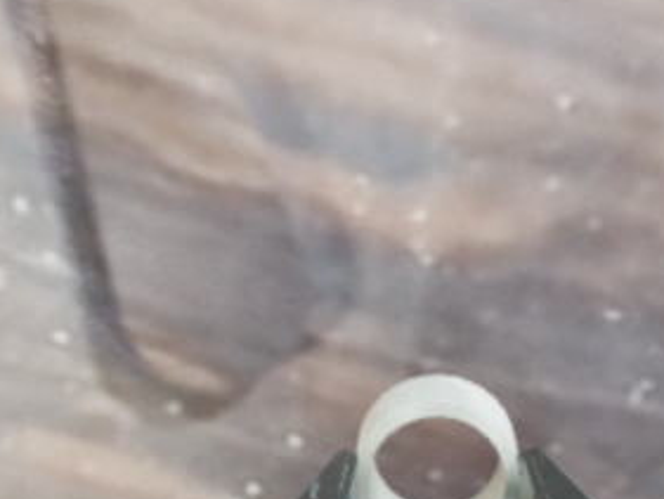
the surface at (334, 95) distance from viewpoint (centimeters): 16.2
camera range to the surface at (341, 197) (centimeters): 16.6
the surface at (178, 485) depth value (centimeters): 18.1
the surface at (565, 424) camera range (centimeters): 17.2
